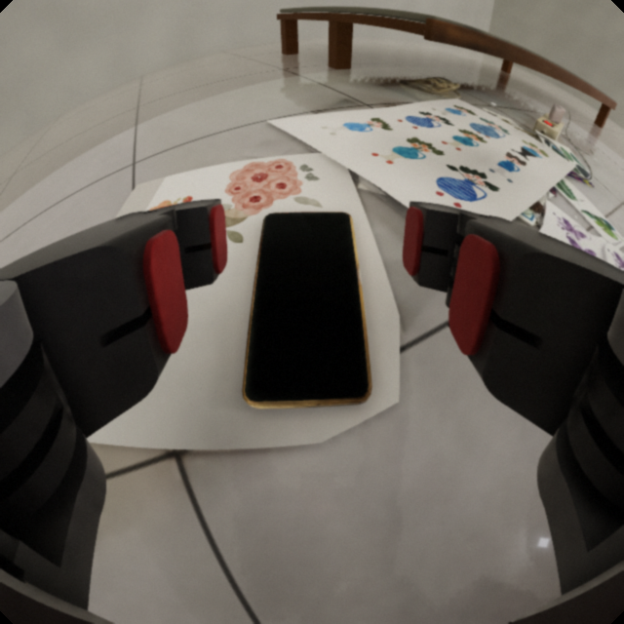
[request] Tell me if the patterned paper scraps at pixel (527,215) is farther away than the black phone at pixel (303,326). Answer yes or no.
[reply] yes
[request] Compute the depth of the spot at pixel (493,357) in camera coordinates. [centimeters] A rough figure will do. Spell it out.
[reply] seven centimetres
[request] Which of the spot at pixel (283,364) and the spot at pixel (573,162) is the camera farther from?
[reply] the spot at pixel (573,162)
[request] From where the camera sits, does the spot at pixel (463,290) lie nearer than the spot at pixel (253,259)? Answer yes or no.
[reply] yes
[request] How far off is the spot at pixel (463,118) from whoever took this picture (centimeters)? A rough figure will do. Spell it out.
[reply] forty-four centimetres
